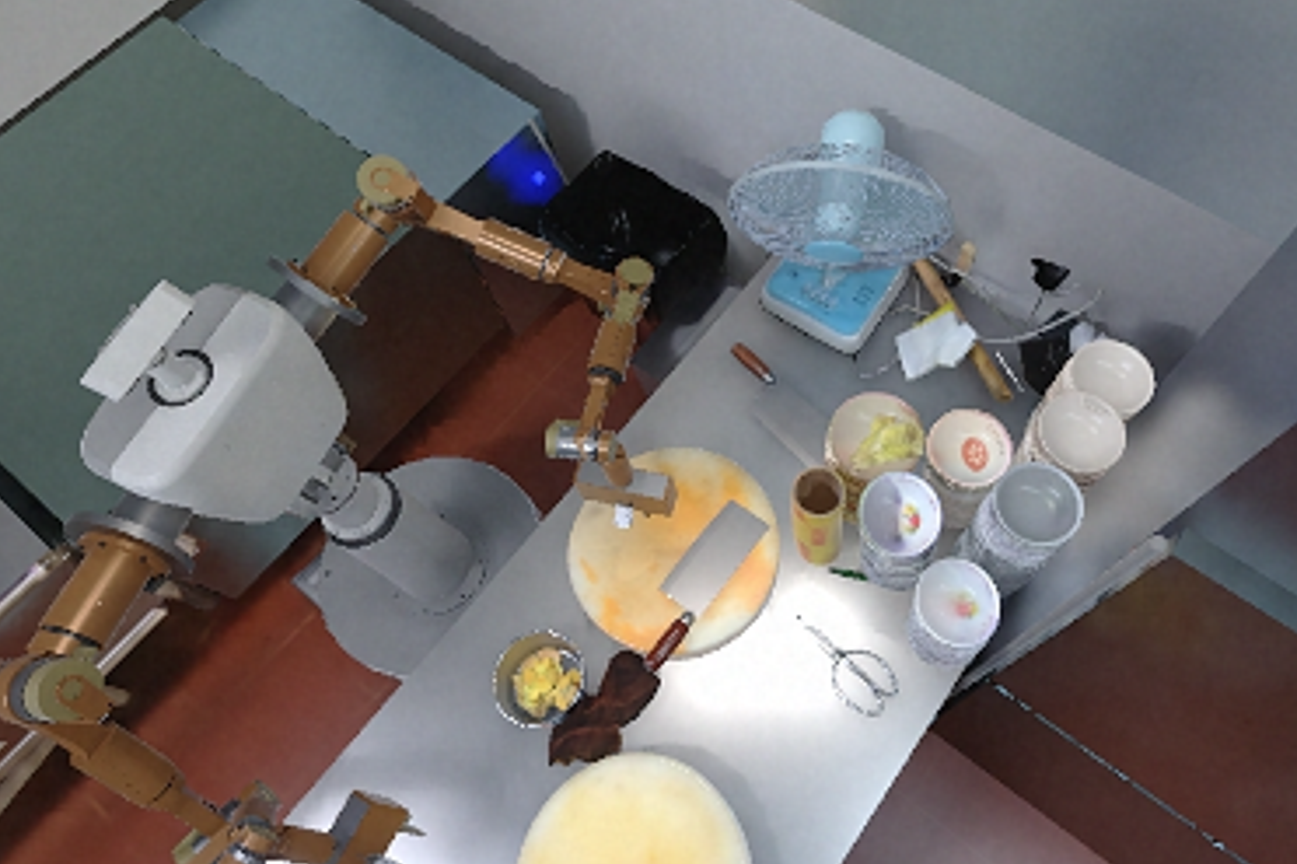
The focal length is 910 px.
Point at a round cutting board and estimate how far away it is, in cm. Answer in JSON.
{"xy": [617, 578], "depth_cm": 160.4}
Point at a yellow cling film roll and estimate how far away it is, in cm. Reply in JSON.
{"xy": [819, 519], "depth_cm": 140.0}
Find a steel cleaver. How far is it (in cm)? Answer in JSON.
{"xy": [707, 561], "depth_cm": 160.3}
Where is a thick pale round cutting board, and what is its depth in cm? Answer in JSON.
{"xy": [641, 834], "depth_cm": 144.1}
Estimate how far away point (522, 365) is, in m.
2.800
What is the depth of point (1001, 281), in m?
1.850
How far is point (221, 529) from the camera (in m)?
2.095
